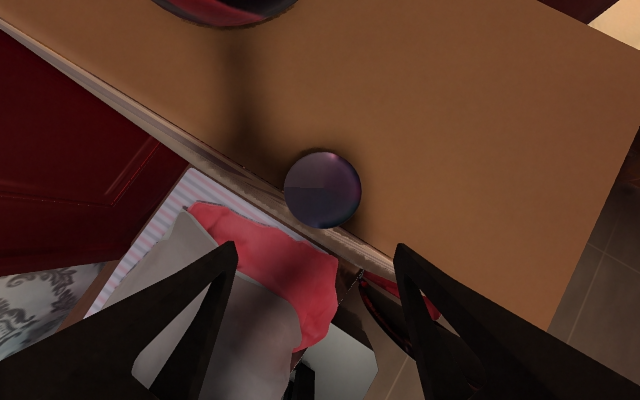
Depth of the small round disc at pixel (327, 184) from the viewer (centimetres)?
around 14.6 cm
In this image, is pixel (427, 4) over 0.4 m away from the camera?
no
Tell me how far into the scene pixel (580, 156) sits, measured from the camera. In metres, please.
around 0.166 m
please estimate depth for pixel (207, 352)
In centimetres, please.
around 8.7 cm
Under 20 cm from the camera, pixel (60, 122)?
no
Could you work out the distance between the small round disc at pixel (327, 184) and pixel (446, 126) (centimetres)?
around 10.9 cm
